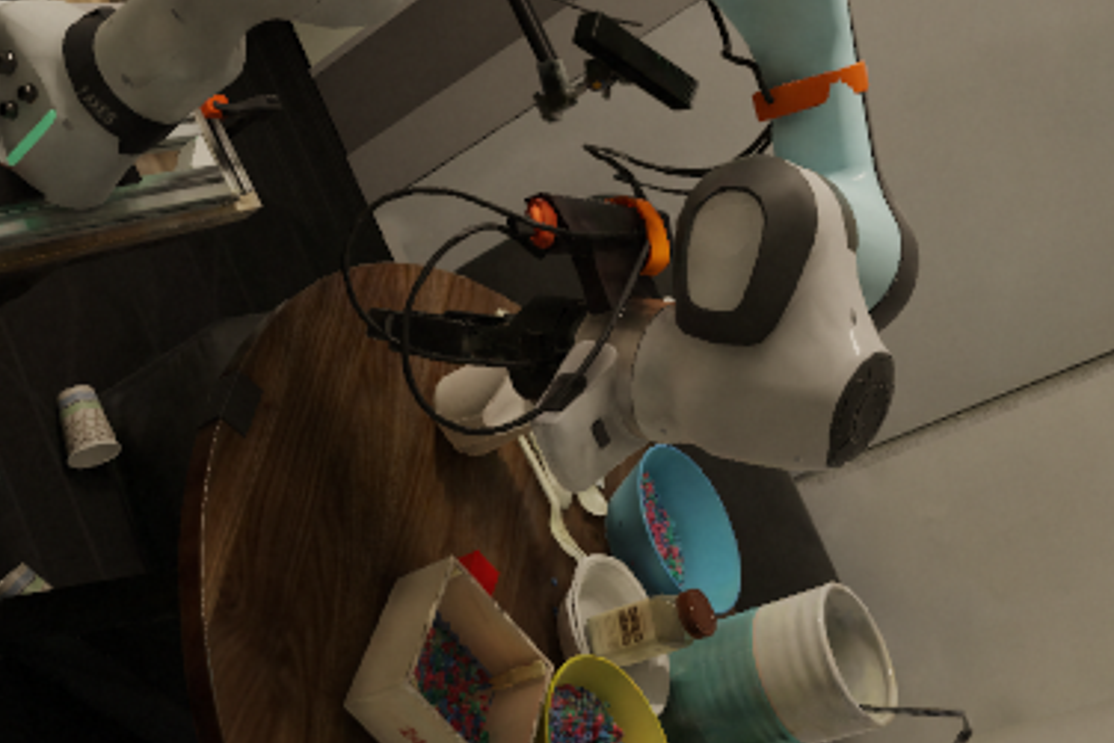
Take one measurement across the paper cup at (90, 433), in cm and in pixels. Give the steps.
Real size ≈ 13.6 cm
Edges: (81, 384), (96, 464)
Apparent size = √((96 − 81)² + (464 − 384)²) = 81 px
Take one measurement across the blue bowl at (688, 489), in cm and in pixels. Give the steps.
Real size ≈ 17.3 cm
Edges: (625, 476), (734, 605)
Apparent size = √((734 − 625)² + (605 − 476)²) = 169 px
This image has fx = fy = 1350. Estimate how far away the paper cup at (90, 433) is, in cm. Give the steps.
Depth = focal length × real size / apparent size = 1350 × 13.6 / 81 = 226.7 cm
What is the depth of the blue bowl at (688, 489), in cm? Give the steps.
Depth = focal length × real size / apparent size = 1350 × 17.3 / 169 = 138.2 cm
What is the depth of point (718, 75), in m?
2.699
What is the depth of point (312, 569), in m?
1.007
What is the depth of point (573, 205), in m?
0.825
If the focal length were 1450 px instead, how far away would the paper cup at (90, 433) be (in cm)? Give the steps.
Depth = focal length × real size / apparent size = 1450 × 13.6 / 81 = 243.5 cm
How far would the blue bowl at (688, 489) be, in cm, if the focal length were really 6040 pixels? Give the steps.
Depth = focal length × real size / apparent size = 6040 × 17.3 / 169 = 618.3 cm
